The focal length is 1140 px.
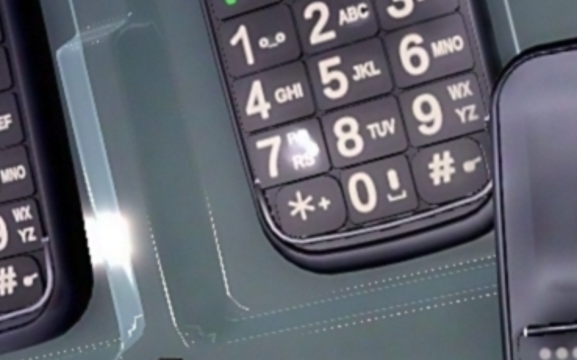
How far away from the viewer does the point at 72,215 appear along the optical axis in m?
0.246

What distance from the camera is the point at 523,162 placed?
189 mm

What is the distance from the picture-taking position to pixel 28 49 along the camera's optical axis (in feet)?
0.797

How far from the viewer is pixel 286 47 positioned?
21.8 centimetres

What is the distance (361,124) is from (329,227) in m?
0.021

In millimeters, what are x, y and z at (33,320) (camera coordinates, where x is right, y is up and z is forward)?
(-53, -29, 242)

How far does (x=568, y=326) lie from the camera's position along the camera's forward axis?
0.186 m

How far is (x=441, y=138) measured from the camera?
0.683 ft

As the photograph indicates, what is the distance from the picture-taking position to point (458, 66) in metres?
0.206

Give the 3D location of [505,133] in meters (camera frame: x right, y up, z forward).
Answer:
(0.036, 0.008, 0.189)

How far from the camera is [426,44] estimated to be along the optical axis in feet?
0.684

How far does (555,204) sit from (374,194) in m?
0.039
